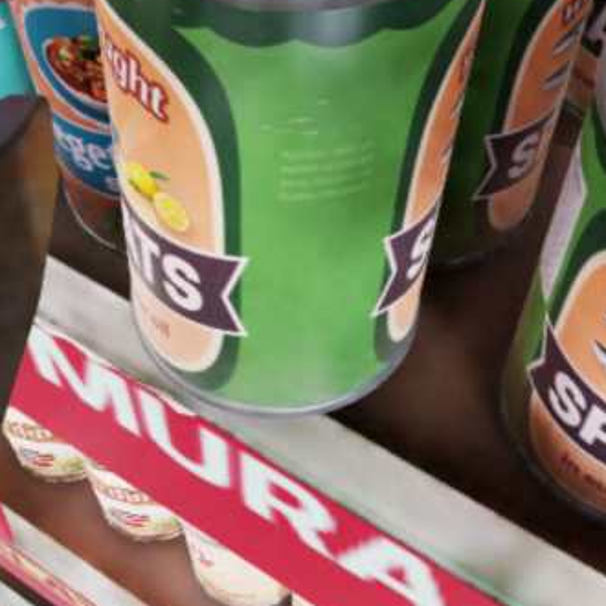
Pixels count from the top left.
What is the depth value of point (318, 443)?

That's 18.0 centimeters.

Next: point (13, 472) or point (436, 384), which is closer to the camera?

Point (436, 384) is nearer the lens.

Is point (79, 386) at less than 30 centimeters from the camera?

yes

Depth estimate for point (145, 322), please.

Close to 18.0 centimeters.

Estimate the distance between the camera and point (289, 507).

It's roughly 19.0 centimeters from the lens.

If I'm looking through this camera, how far away is point (562, 564)?

Around 16.9 centimeters.

